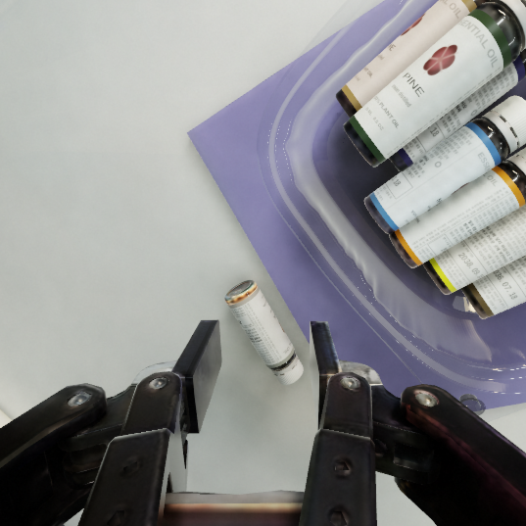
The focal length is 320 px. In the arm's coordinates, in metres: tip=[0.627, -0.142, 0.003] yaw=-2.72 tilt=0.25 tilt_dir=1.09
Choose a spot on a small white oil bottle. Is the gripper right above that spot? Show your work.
Small white oil bottle: at (266, 337)
Going straight down, the gripper lands at: (297, 260)
Offset right in the image: about -0.017 m
Offset up in the image: about -0.049 m
Image right, in the arm's axes = (cos(yaw), sin(yaw)) = (cos(-2.72), sin(-2.72)) = (-0.912, -0.409)
Image up, in the arm's axes = (-sin(yaw), cos(yaw)) = (0.409, -0.912)
Move = offset right * image right + offset up * image up = -0.017 * (-0.912, -0.409) + (-0.049) * (0.409, -0.912) = (-0.005, 0.052) m
Goal = tip + move = (0.627, -0.142) + (-0.005, 0.052) = (0.622, -0.090) m
Length of the move = sqrt((-0.005)^2 + 0.052^2) = 0.052 m
Lined up (within 0.02 m)? 0.052 >= 0.02, so no
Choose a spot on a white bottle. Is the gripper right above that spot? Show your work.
White bottle: at (417, 90)
Going straight down, the gripper lands at: (297, 260)
Offset right in the image: about 0.052 m
Offset up in the image: about 0.095 m
Image right, in the arm's axes = (cos(yaw), sin(yaw)) = (cos(-2.72), sin(-2.72)) = (-0.912, -0.409)
Image up, in the arm's axes = (-sin(yaw), cos(yaw)) = (0.409, -0.912)
Move = offset right * image right + offset up * image up = 0.052 * (-0.912, -0.409) + 0.095 * (0.409, -0.912) = (-0.009, -0.108) m
Goal = tip + move = (0.627, -0.142) + (-0.009, -0.108) = (0.618, -0.250) m
Length of the move = sqrt((-0.009)^2 + (-0.108)^2) = 0.108 m
Lined up (within 0.02 m)? 0.108 >= 0.02, so no
